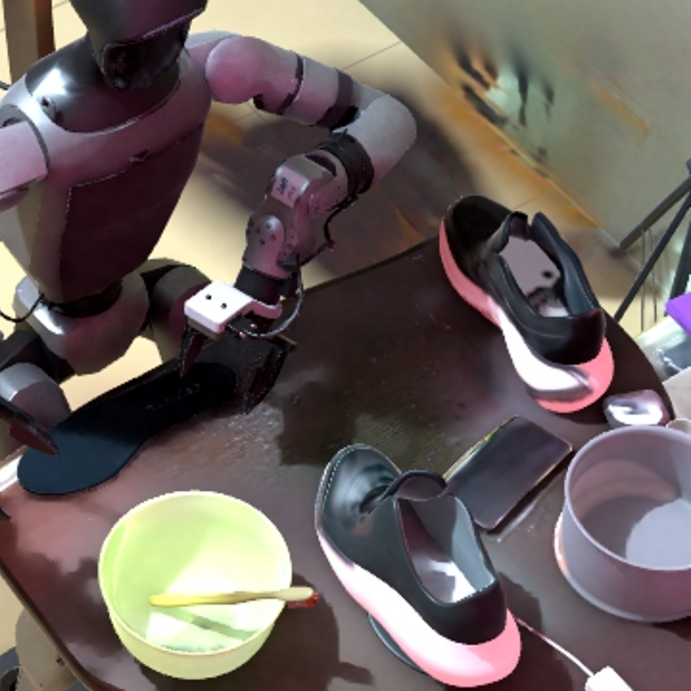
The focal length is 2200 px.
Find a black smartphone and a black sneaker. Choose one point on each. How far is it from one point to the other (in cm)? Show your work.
Black smartphone: at (524, 457), depth ≈ 227.6 cm
Black sneaker: at (381, 546), depth ≈ 211.0 cm
Offset across the image ≈ 18.8 cm
Depth offset = 227.6 - 211.0 = 16.6 cm
Distance = √(offset across the image² + depth offset²) = √(18.8² + 16.6²) = 25.1 cm
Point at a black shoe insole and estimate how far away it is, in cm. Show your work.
Position in the image: (110, 448)
Edges: (19, 483), (235, 375)
Apparent size = √((235 - 19)² + (483 - 375)²) = 241 px
Actual size ≈ 26.6 cm
Depth = focal length · actual size / apparent size = 2200 · 26.6 / 241 = 242.8 cm
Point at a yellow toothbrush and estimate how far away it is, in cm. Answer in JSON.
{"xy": [294, 594], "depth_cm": 207.5}
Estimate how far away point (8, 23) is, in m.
3.501
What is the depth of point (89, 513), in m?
2.266
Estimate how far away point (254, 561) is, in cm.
218.0
